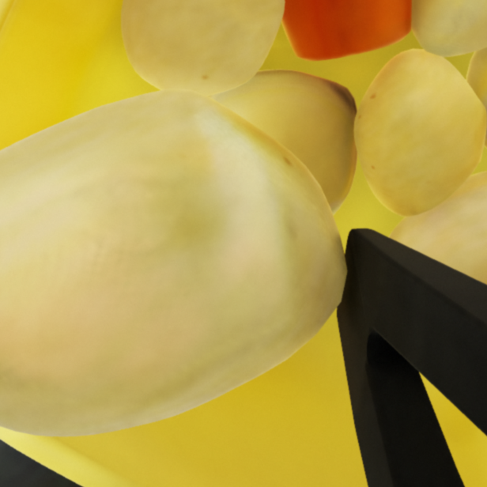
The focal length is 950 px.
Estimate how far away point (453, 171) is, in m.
0.231
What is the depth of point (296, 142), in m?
0.236
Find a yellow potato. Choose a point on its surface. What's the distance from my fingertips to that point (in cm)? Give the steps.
Where the fingertips would meet: pixel (130, 268), depth: about 12.8 cm
Yellow potato: pixel (44, 282), depth: about 10.3 cm
Forward = object depth - fingertip depth = 10.3 - 12.8 = -2.5 cm
Right of the fingertips: about -1.0 cm
Down from the fingertips: about 0.0 cm
Total distance = sqrt(forward^2 + right^2 + down^2) = sqrt((-2.5)^2 + (-1.0)^2 + 0.0^2) = 2.7 cm
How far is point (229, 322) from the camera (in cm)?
10.5
